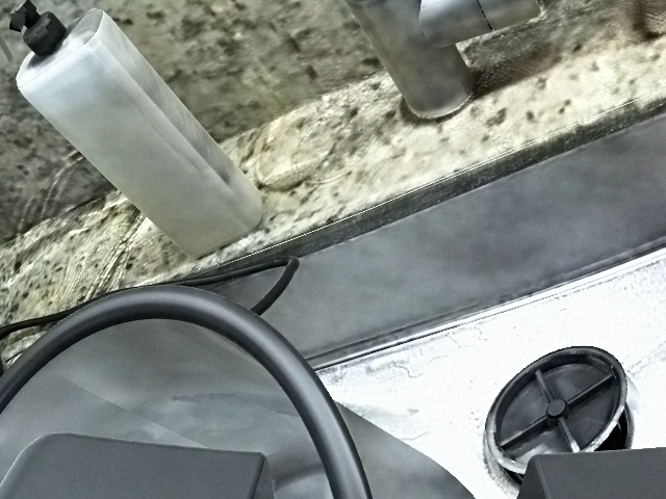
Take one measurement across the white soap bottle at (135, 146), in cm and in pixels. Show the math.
Real size ≈ 6.6 cm
Endpoints: (103, 175), (184, 105)
Size in pixels = sqrt((184 - 103)^2 + (175 - 105)^2) = 107 px
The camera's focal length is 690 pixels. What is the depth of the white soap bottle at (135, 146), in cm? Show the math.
Distance = focal length * real size / size in pixels = 690 * 6.6 / 107 = 42.6 cm
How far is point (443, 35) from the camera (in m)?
0.405
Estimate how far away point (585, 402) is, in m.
0.427
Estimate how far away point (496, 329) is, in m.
0.505
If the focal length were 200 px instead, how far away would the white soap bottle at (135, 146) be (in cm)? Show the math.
Distance = focal length * real size / size in pixels = 200 * 6.6 / 107 = 12.3 cm
